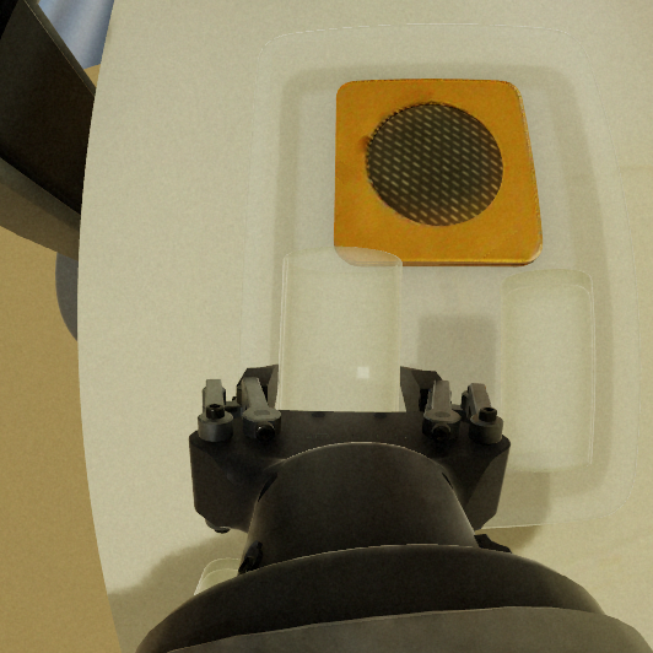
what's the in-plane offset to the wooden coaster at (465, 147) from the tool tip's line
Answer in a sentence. The sideways and vertical offset from the gripper's axis to the wooden coaster at (465, 147) is 95 millimeters to the right and 139 millimeters up.
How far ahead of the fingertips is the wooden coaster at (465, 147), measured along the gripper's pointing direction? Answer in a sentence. Projected onto the approach axis, the distance from the fingertips to the wooden coaster at (465, 147) comes to 79 millimeters.
